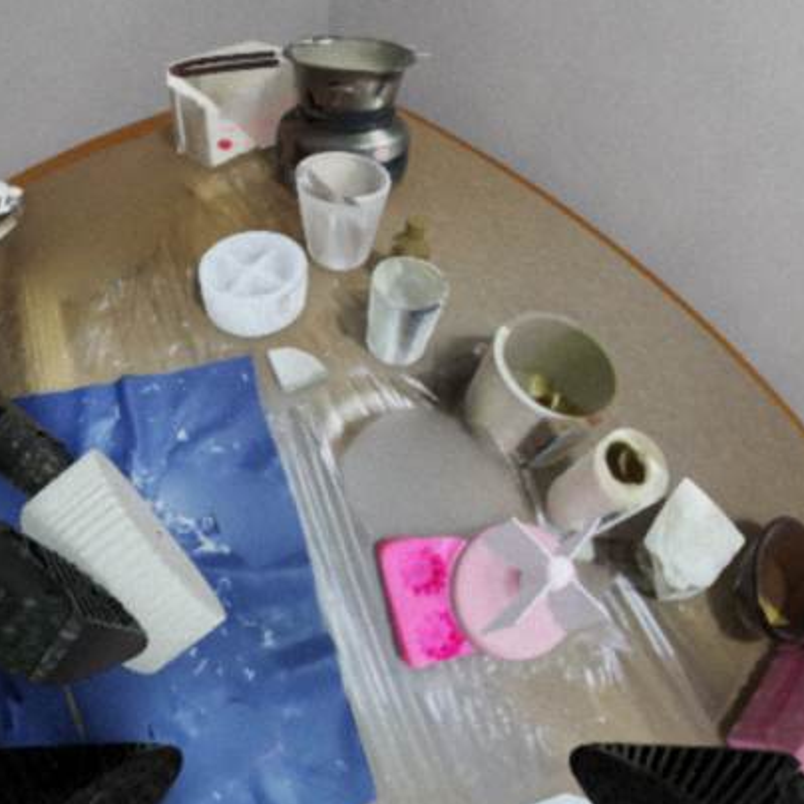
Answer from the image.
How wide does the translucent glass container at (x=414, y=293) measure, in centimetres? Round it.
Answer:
5 cm
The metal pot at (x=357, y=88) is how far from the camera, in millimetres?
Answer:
379 mm
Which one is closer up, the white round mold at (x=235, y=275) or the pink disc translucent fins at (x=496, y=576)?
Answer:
the pink disc translucent fins
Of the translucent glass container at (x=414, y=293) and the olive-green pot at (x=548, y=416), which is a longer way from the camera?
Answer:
the translucent glass container
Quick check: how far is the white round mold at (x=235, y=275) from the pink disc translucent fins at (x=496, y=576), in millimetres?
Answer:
307 mm
